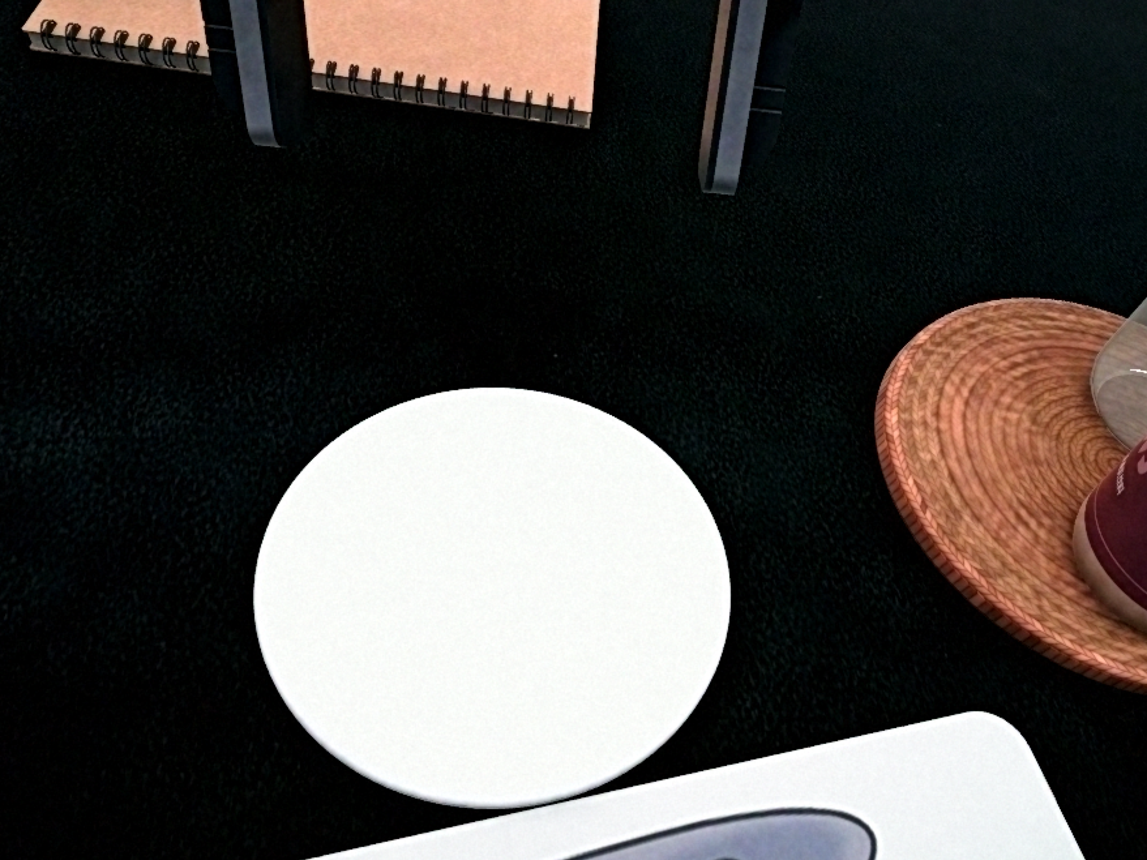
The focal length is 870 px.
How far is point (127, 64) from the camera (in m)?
0.335
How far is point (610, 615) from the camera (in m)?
0.231
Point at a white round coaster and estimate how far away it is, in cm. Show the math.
Pixel: (487, 653)
Edges: (253, 598), (730, 598)
Span in pixels = 730 - 253 = 477 px
Actual span ≈ 12.3 cm
Distance from the camera = focal length * actual span / span in pixels = 870 * 12.3 / 477 = 22.4 cm
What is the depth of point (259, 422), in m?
0.255
